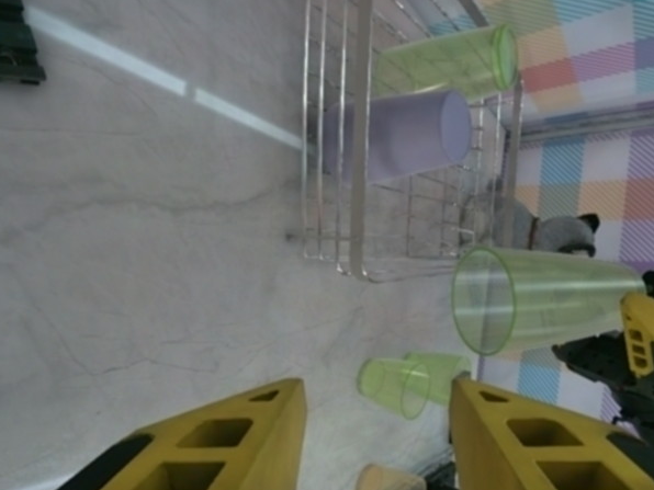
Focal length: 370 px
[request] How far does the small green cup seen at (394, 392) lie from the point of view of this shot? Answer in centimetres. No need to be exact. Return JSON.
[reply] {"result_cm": 43}
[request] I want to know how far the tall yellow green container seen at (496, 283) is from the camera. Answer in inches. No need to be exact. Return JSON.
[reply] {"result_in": 12}
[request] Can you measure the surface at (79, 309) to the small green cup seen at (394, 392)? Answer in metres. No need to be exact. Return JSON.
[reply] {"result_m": 0.32}
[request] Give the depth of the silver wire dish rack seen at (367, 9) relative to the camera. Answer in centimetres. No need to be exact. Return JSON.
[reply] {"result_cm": 31}
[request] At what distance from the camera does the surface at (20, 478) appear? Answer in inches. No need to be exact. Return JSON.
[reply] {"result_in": 10}
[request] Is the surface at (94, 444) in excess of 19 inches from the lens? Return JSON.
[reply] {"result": false}
